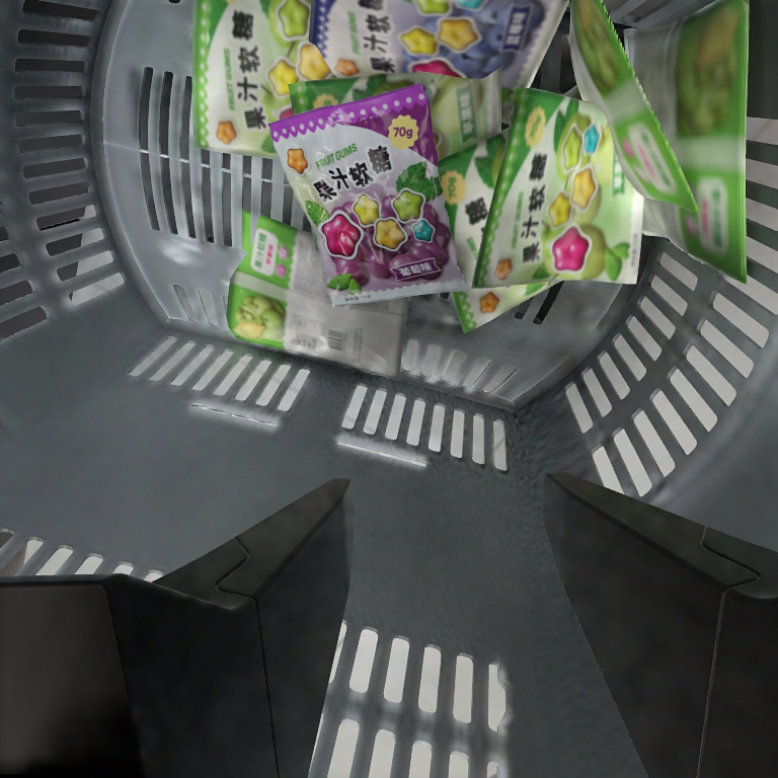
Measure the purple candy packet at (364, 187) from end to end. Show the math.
Physical size ≈ 12.7 cm
Edges: (345, 103), (391, 299)
Size in pixels = √((391 - 345)² + (299 - 103)²) = 201 px
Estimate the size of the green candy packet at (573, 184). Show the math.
Physical size ≈ 10.0 cm
Edges: (554, 280), (590, 102)
Size in pixels = √((590 - 554)² + (280 - 102)²) = 182 px
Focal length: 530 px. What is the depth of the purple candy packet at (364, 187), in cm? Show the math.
Depth = focal length × physical size / size in pixels = 530 × 12.7 / 201 = 33.5 cm
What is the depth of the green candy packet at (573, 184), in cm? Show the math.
Depth = focal length × physical size / size in pixels = 530 × 10.0 / 182 = 29.1 cm
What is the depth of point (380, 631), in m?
0.265
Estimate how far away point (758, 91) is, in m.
0.222
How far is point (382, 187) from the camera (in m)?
0.325
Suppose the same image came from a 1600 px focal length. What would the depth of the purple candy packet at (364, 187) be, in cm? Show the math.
Depth = focal length × physical size / size in pixels = 1600 × 12.7 / 201 = 101.1 cm
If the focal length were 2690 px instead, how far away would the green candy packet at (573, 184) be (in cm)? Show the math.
Depth = focal length × physical size / size in pixels = 2690 × 10.0 / 182 = 147.8 cm
